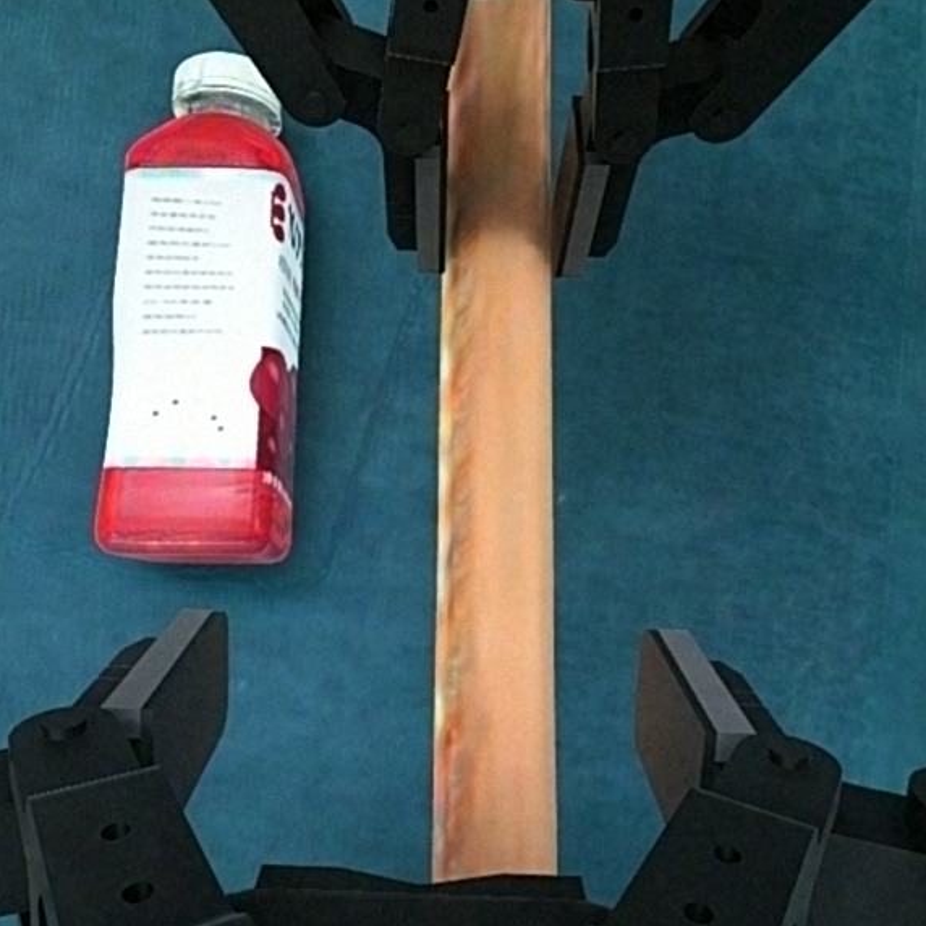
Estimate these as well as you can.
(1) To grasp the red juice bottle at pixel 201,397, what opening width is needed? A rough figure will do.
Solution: 7 centimetres
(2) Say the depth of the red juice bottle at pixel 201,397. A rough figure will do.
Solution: 30 centimetres
